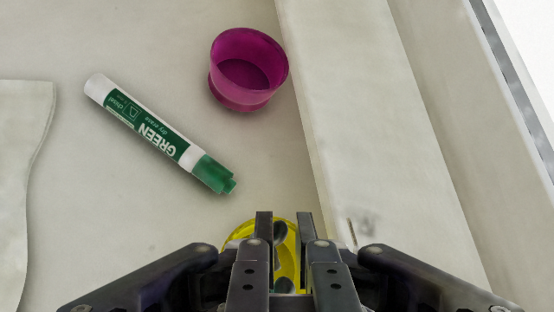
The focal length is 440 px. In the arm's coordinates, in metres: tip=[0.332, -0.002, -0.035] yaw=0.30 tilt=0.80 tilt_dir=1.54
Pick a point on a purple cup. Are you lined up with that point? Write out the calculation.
Purple cup: at (241, 74)
Going straight down, the gripper lands at: (266, 247)
Error right in the picture ≈ -0.006 m
Error up in the picture ≈ 0.159 m
Picture right, in the arm's axes = (cos(yaw), sin(yaw)) = (cos(0.30), sin(0.30)) = (0.955, 0.296)
Picture up, in the arm's axes = (-sin(yaw), cos(yaw)) = (-0.296, 0.955)
Move = error right · picture right + error up · picture up = -0.006 · (0.955, 0.296) + 0.159 · (-0.296, 0.955) = (-0.053, 0.150) m
Goal = tip + move = (0.332, -0.002) + (-0.053, 0.150) = (0.279, 0.148) m
Length of the move = √((-0.053)² + 0.150²) = 0.159 m
Lined up (within 0.02 m)? 0.159 ≥ 0.02, so no
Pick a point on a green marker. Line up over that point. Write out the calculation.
Green marker: at (173, 145)
Going straight down, the gripper lands at: (266, 247)
Error right in the picture ≈ -0.052 m
Error up in the picture ≈ 0.078 m
Picture right, in the arm's axes = (cos(yaw), sin(yaw)) = (cos(0.30), sin(0.30)) = (0.955, 0.296)
Picture up, in the arm's axes = (-sin(yaw), cos(yaw)) = (-0.296, 0.955)
Move = error right · picture right + error up · picture up = -0.052 · (0.955, 0.296) + 0.078 · (-0.296, 0.955) = (-0.073, 0.059) m
Goal = tip + move = (0.332, -0.002) + (-0.073, 0.059) = (0.259, 0.057) m
Length of the move = √((-0.073)² + 0.059²) = 0.094 m
Lined up before the move (within 0.02 m)? 0.094 ≥ 0.02, so no
